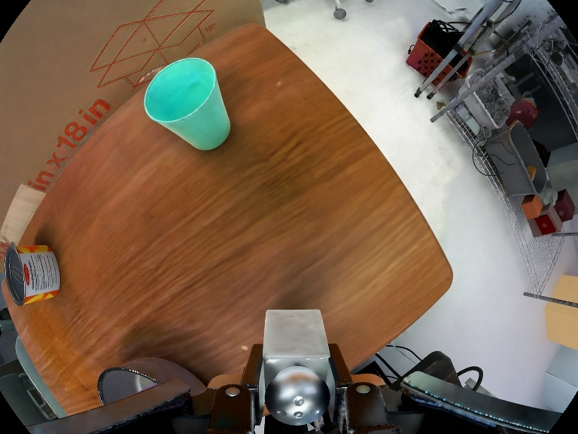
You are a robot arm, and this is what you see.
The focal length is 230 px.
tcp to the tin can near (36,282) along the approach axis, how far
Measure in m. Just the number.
0.030
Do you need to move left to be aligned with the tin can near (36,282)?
Yes.
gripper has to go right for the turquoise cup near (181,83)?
No.
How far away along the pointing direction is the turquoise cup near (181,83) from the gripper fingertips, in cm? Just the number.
2.1
